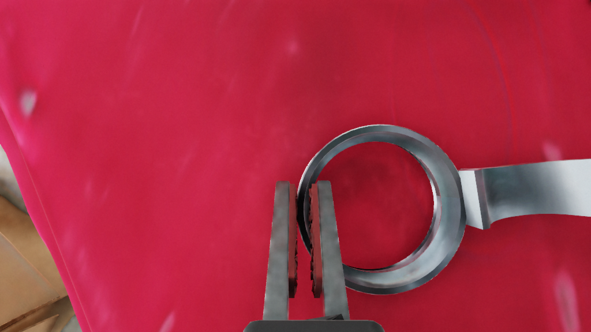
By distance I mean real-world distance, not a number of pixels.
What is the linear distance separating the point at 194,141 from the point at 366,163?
0.094 m

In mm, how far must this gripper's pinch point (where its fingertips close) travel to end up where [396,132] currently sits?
47

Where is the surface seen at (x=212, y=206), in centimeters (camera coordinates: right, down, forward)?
(-4.5, 2.2, 17.4)

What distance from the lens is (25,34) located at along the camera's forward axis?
0.592 ft

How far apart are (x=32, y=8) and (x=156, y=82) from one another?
0.084 m

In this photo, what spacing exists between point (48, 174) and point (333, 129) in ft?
0.529

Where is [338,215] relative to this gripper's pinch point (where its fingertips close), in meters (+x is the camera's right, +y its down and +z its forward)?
(0.020, 0.014, 0.037)

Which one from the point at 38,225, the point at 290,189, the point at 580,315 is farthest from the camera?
the point at 38,225

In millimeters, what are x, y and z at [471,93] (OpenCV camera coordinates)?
(93, -39, 168)

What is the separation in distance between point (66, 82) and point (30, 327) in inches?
28.20

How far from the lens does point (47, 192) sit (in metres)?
0.178

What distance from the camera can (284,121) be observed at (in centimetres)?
17.3

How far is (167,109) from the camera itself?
0.176 metres

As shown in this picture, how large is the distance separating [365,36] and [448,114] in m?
0.061

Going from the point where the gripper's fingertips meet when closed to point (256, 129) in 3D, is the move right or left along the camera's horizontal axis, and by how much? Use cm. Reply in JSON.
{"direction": "left", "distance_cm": 2.4}

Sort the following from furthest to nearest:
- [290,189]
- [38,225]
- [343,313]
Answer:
[38,225]
[290,189]
[343,313]

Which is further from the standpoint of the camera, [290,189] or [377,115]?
[377,115]

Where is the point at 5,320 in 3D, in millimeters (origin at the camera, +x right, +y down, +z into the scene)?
(-544, 289, 597)

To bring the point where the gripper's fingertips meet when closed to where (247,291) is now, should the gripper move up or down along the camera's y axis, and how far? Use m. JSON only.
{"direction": "down", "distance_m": 0.055}

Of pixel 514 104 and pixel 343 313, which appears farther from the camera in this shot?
pixel 514 104

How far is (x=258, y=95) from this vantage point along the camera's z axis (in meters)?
0.174

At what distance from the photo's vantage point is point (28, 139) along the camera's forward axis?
179mm

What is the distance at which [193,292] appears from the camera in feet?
0.569

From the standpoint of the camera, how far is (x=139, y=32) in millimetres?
177

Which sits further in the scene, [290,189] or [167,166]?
[167,166]

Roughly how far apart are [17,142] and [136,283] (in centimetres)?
10.6

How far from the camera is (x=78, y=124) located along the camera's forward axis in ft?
0.585
